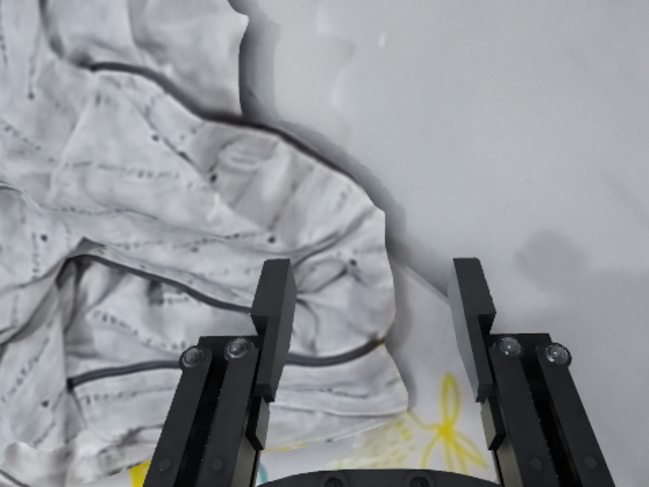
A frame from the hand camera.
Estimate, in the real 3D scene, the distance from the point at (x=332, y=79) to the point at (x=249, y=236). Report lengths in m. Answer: approximately 0.066m
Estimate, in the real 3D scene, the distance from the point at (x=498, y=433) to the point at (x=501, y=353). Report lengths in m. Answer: approximately 0.017m
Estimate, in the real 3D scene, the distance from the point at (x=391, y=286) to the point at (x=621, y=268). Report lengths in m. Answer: approximately 0.087m
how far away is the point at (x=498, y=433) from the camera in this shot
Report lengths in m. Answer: approximately 0.084m
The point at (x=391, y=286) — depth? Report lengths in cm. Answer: approximately 14.6cm
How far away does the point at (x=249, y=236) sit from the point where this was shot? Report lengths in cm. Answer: approximately 14.9cm
